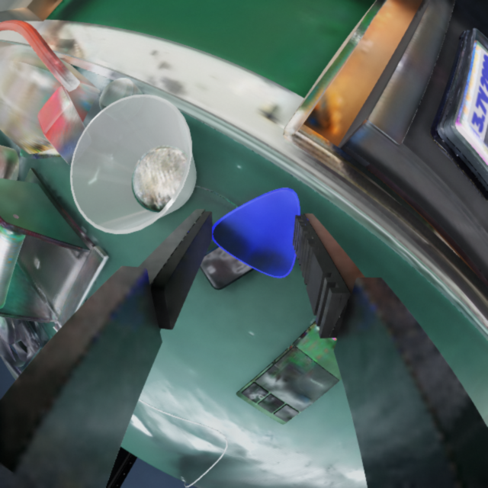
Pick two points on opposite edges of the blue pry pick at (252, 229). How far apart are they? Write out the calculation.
True size: about 3.2 cm
Endpoints: (212, 226), (293, 233)
Apparent size = sqrt((293 - 212)^2 + (233 - 226)^2) = 81 px
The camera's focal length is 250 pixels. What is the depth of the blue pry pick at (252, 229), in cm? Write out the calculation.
Depth = focal length * true size / apparent size = 250 * 3.2 / 81 = 9.9 cm
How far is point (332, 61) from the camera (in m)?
0.12
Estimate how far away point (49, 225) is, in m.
0.14
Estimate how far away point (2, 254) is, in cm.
11.0
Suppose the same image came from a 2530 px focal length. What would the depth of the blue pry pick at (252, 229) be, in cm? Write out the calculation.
Depth = focal length * true size / apparent size = 2530 * 3.2 / 81 = 100.0 cm
